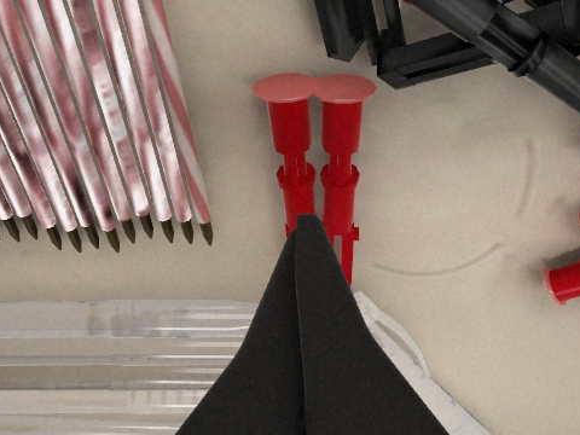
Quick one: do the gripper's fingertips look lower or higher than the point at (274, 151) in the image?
Lower

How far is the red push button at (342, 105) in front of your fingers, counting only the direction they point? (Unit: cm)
2

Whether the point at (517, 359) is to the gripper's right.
Yes

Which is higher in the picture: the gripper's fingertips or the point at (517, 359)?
The gripper's fingertips

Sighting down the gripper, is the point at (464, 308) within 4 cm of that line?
No

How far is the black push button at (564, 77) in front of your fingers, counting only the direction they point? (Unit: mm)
6

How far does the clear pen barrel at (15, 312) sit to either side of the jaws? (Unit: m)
left 0.06

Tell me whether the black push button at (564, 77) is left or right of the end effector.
right

